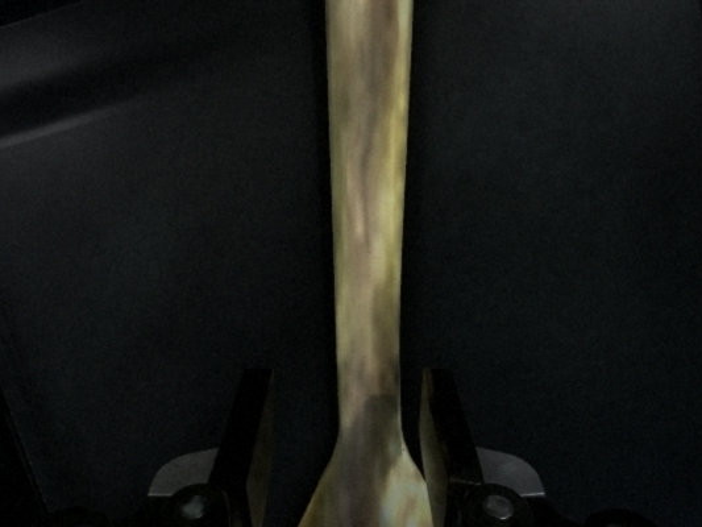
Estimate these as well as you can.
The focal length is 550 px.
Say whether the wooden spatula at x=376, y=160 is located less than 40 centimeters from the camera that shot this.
yes

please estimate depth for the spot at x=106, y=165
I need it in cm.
16.1 centimeters

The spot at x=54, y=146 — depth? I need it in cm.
16.1 centimeters

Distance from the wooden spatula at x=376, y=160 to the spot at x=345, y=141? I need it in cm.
1.0 centimeters

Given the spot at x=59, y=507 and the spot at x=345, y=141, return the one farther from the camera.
the spot at x=59, y=507

